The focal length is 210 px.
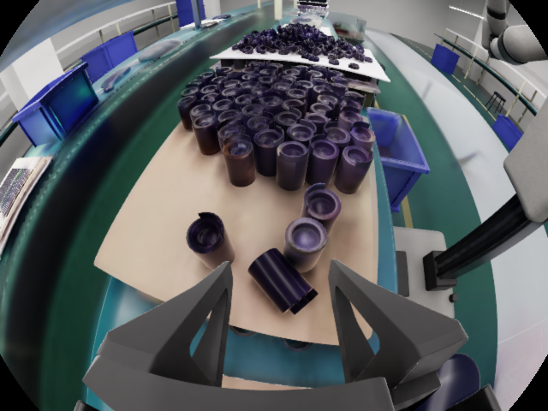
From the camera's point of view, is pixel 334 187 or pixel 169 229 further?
pixel 334 187

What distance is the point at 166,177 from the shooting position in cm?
23.8

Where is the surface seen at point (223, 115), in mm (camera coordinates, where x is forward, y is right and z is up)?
(235, -60, 107)

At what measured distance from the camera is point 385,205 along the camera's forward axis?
0.287 meters

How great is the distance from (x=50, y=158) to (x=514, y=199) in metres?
1.282

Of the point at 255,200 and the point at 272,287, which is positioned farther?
the point at 255,200

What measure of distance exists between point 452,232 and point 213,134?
1.485 m

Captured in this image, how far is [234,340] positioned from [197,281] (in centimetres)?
8.4

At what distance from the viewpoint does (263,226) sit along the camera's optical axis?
202mm

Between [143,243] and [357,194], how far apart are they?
23.3cm

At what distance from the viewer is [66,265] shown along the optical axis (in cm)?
23.2

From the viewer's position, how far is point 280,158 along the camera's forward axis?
191 mm

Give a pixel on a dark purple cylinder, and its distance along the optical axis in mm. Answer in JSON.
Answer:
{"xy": [295, 170], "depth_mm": 196}

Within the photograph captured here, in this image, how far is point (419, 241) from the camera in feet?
2.684

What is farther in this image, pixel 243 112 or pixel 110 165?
pixel 110 165

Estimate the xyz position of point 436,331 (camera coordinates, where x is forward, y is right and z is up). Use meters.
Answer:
(0.037, 0.042, -0.032)

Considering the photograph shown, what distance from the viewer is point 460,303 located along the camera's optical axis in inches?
31.26

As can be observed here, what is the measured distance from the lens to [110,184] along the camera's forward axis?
0.324 meters
